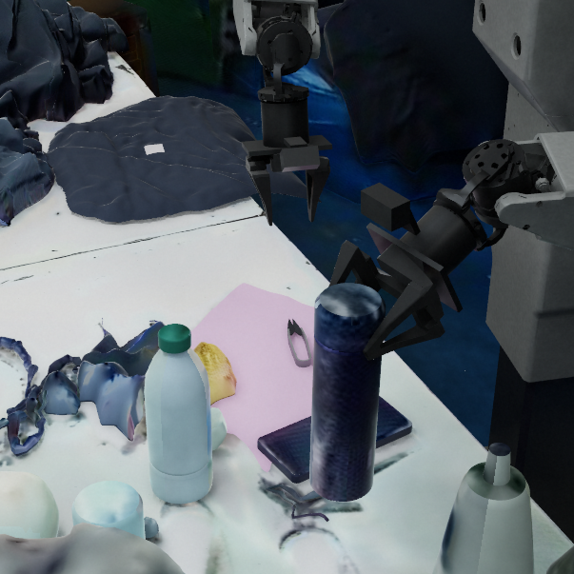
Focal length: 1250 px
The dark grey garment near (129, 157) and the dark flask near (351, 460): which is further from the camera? the dark grey garment
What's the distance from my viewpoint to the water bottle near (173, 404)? 4.2 feet
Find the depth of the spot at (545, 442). 6.1 feet
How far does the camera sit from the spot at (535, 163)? 4.1 feet
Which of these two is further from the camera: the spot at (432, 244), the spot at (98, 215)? the spot at (98, 215)
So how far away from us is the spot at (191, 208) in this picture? 6.3 feet
